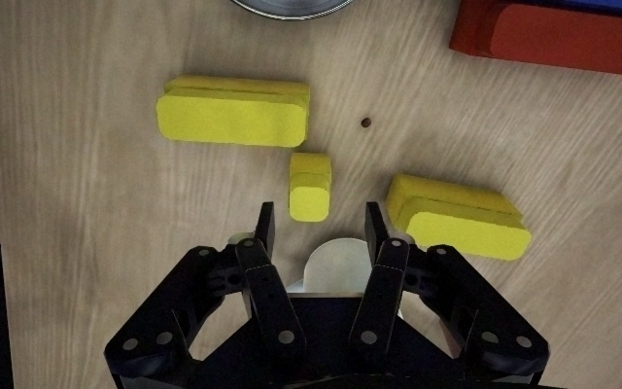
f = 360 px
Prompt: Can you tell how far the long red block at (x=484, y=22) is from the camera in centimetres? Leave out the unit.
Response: 21.1

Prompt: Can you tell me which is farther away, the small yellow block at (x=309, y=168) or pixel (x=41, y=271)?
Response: pixel (x=41, y=271)

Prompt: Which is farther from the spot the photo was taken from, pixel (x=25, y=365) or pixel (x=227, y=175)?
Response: pixel (x=25, y=365)

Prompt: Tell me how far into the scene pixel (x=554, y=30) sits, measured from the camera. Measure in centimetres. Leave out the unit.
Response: 19.9

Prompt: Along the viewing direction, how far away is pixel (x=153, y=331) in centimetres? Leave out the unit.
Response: 11.8

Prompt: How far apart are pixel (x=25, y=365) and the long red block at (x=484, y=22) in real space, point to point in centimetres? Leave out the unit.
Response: 56.1

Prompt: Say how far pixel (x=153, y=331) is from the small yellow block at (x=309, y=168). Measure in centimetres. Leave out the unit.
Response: 17.0

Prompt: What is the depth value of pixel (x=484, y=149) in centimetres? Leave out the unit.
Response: 29.4

